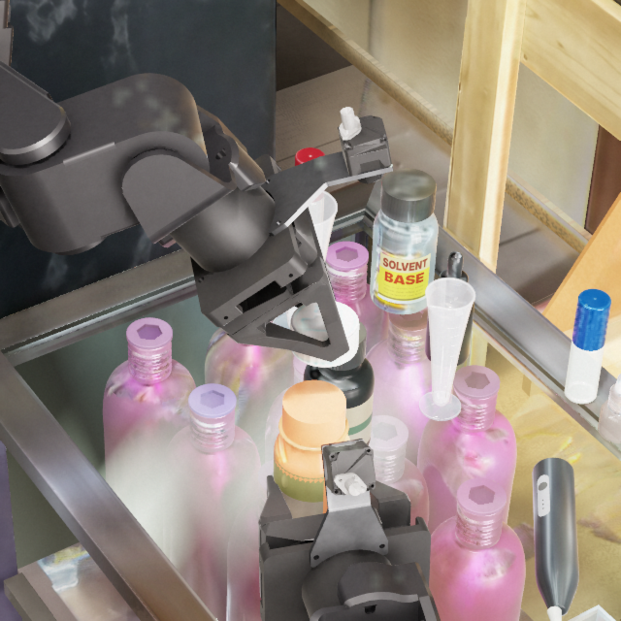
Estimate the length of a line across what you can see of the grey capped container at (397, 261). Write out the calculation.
True span ≈ 5.0 cm
Opposite edges: (371, 260), (434, 264)
Apparent span = √((434 - 371)² + (264 - 260)²) = 63 px
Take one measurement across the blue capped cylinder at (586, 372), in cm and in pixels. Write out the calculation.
True span ≈ 2.4 cm
Opposite edges: (567, 370), (599, 375)
Apparent span = √((599 - 567)² + (375 - 370)²) = 32 px
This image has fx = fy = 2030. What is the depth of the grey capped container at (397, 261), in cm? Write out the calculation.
Distance from the camera = focal length · true span / apparent span = 2030 · 5.0 / 63 = 161.1 cm
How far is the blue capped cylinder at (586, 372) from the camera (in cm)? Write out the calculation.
Distance from the camera = focal length · true span / apparent span = 2030 · 2.4 / 32 = 152.2 cm
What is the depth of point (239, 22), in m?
2.099
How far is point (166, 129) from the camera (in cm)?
108.4
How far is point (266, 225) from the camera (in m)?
1.147
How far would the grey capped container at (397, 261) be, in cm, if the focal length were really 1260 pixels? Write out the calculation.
Distance from the camera = focal length · true span / apparent span = 1260 · 5.0 / 63 = 100.0 cm
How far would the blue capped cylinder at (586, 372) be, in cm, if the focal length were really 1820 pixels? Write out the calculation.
Distance from the camera = focal length · true span / apparent span = 1820 · 2.4 / 32 = 136.5 cm
